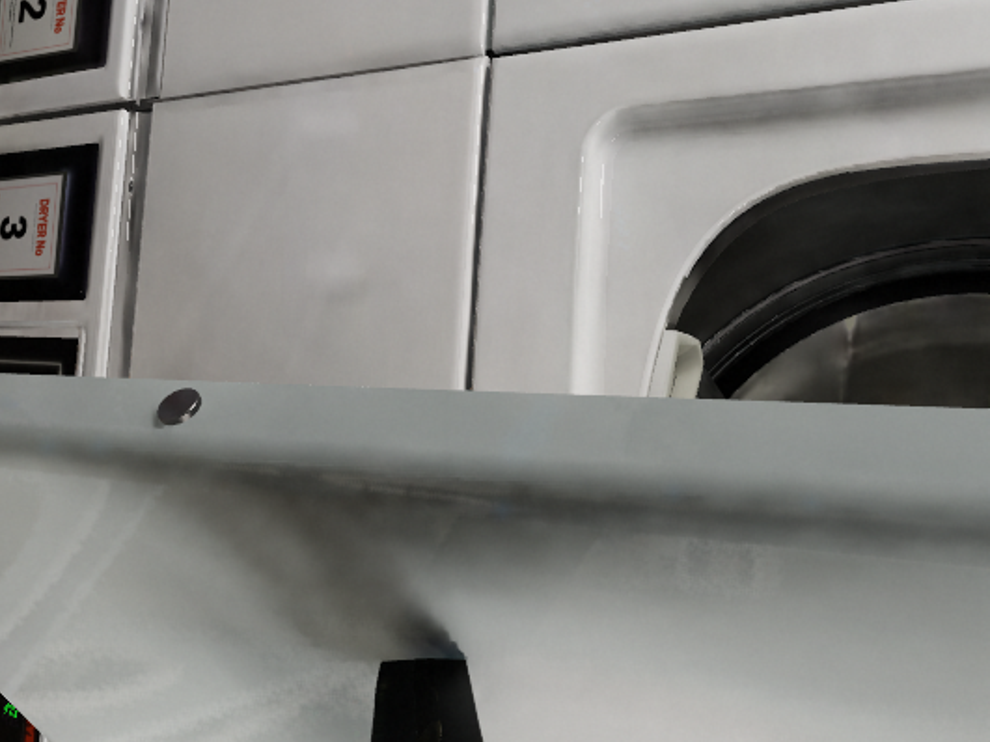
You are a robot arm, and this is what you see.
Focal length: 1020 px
The sideways correction needed to align the end effector with the surface at (8, 578) is 66 millimetres to the left.
The approach-axis offset between the TCP and the surface at (8, 578) is 39 millimetres.
Seen from the wrist camera, the surface at (8, 578) sits off the gripper axis vertically, at 11 millimetres up.
